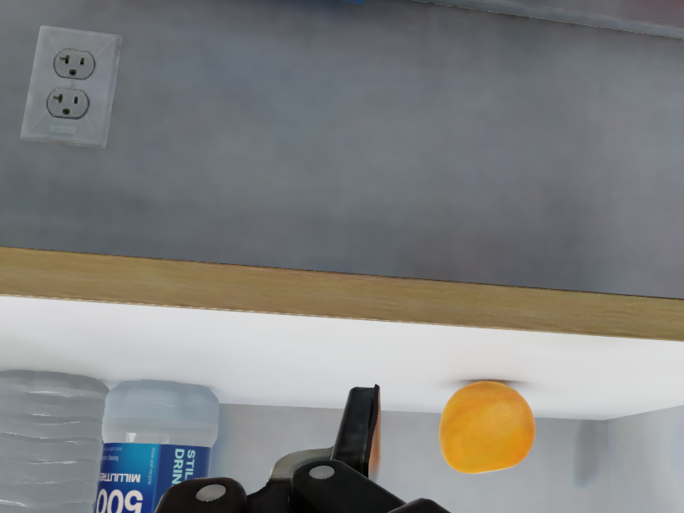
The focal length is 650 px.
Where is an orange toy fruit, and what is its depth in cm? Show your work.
Pixel: (483, 416)
Edge pixels: (439, 427), (535, 427)
Apparent span = 535 - 439 = 96 px
True span ~ 5.3 cm
Depth = focal length * true span / apparent span = 650 * 5.3 / 96 = 35.9 cm
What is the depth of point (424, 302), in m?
0.25
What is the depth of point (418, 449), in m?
0.55
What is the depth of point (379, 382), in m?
0.39
